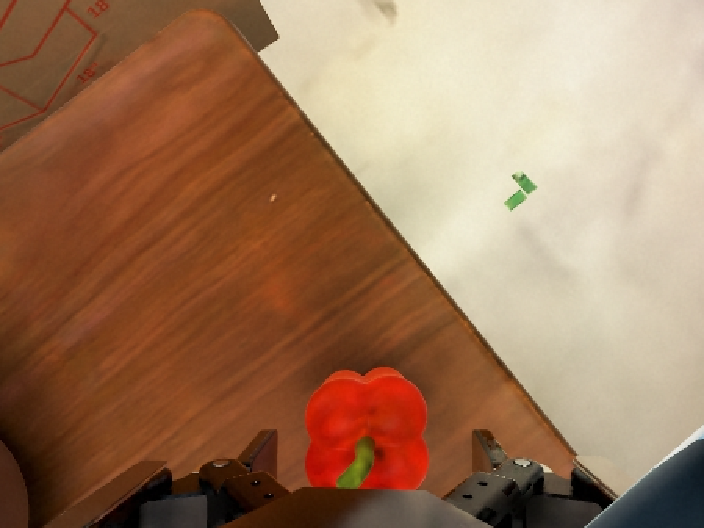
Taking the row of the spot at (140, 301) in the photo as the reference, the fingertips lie below it.
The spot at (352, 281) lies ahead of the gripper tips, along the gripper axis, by 3.1 cm.
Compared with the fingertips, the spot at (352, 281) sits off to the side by 1.1 cm left.
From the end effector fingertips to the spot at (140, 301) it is 12.8 cm.
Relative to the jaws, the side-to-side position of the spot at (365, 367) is 0.6 cm left.
